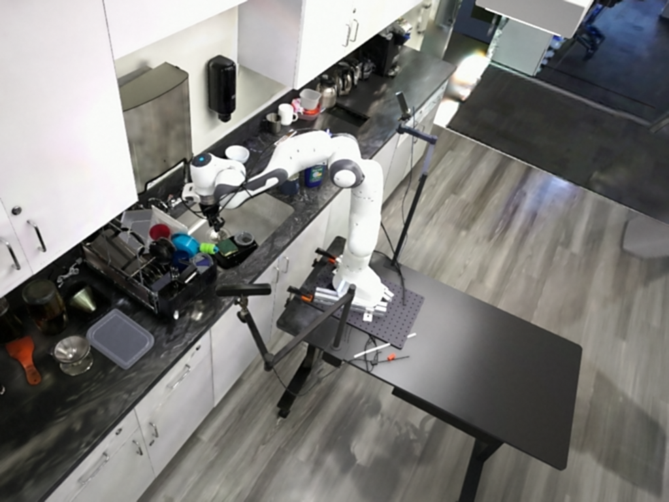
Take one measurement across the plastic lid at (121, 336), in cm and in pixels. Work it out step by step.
Actual size ≈ 15.5 cm
Opposite edges: (107, 356), (133, 320)
Size in the image = √((133 − 107)² + (356 − 320)²) = 44 px
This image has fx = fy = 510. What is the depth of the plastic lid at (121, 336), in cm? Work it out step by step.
Distance from the camera = focal length × actual size ÷ size in the image = 510 × 15.5 ÷ 44 = 179.7 cm
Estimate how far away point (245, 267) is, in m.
2.136
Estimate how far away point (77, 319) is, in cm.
185.2
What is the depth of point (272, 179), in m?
1.630
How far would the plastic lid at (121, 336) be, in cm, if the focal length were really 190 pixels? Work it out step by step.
Distance from the camera = focal length × actual size ÷ size in the image = 190 × 15.5 ÷ 44 = 66.9 cm
